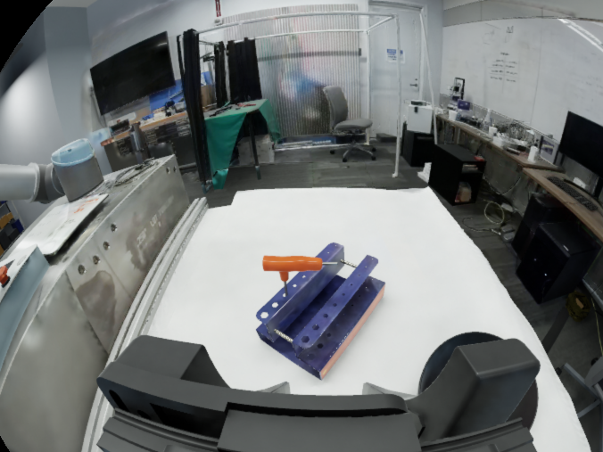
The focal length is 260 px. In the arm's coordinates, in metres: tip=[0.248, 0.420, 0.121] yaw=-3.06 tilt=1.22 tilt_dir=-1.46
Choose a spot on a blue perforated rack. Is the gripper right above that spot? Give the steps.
Blue perforated rack: at (331, 303)
Going straight down, the gripper lands at: (335, 435)
Offset right in the picture ≈ -0.001 m
Offset up in the picture ≈ 0.160 m
Picture right, in the arm's axes = (cos(yaw), sin(yaw)) = (cos(-3.06), sin(-3.06)) = (-0.997, -0.082)
Picture up, in the arm's axes = (-sin(yaw), cos(yaw)) = (0.082, -0.997)
Move = offset right × picture right + offset up × picture up = -0.001 × (-0.997, -0.082) + 0.160 × (0.082, -0.997) = (0.014, -0.159) m
New position = tip + move = (0.248, 0.420) + (0.014, -0.159) = (0.262, 0.261) m
Length of the move = √(0.014² + (-0.159)²) = 0.160 m
Lined up (within 0.02 m)? 0.160 ≥ 0.02, so no
